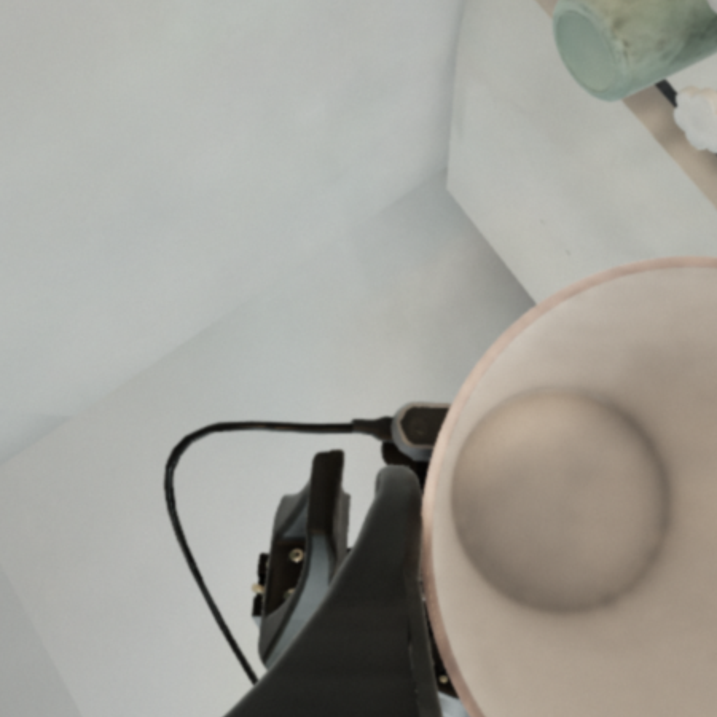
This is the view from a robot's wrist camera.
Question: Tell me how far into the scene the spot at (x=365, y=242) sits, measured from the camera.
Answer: 123.8 cm, roughly.

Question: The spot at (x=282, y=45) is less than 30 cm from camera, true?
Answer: No.

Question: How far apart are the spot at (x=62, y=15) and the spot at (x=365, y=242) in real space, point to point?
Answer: It comes to 80.5 cm.

